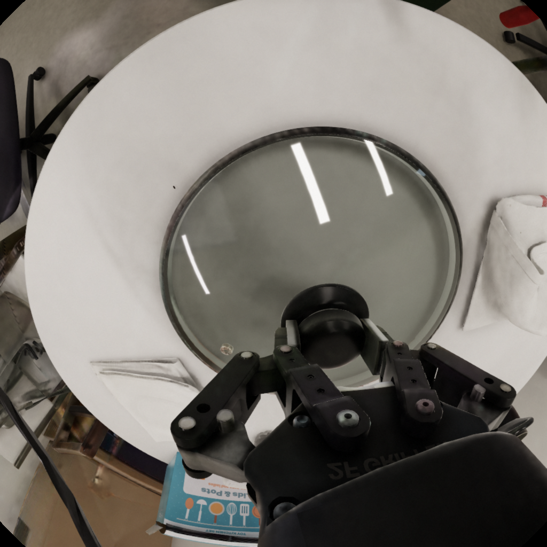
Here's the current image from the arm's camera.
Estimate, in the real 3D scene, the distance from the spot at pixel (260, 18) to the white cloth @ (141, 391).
Looks like 14.6 in.
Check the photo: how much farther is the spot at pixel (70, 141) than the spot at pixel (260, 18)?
About 1.3 in further away.
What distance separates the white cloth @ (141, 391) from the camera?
About 10.0 in from the camera.
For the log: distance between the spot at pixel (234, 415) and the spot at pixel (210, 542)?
Around 18.1 in, point to point.
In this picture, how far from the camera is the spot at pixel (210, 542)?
It's about 10.1 in away.
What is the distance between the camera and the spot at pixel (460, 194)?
It's 6.1 in away.
